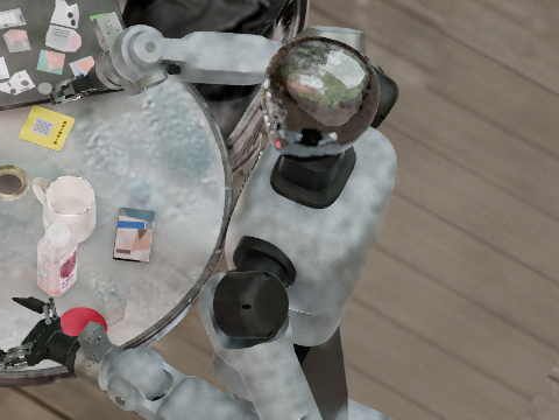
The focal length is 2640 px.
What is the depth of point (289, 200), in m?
3.985
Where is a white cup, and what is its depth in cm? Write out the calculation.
Location: (68, 204)
Edges: (43, 211), (95, 207)
Size in the image = sqrt((95 - 43)^2 + (211 - 207)^2) = 52 px
Physical size: about 9.2 cm
Distance from the camera = focal length * physical size / size in the image = 2640 * 9.2 / 52 = 467.1 cm
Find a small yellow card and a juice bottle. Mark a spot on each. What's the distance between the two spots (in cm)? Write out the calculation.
Small yellow card: at (40, 127), depth: about 480.3 cm
Juice bottle: at (51, 278), depth: about 456.2 cm
Gap in the image plane: about 26.9 cm
Depth gap = 480.3 - 456.2 = 24.1 cm
Distance = sqrt(gap in the image plane^2 + depth gap^2) = sqrt(26.9^2 + 24.1^2) = 36.1 cm
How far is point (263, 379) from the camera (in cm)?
397.6
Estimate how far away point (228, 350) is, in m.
3.970
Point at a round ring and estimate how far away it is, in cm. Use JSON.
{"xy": [11, 197], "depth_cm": 471.8}
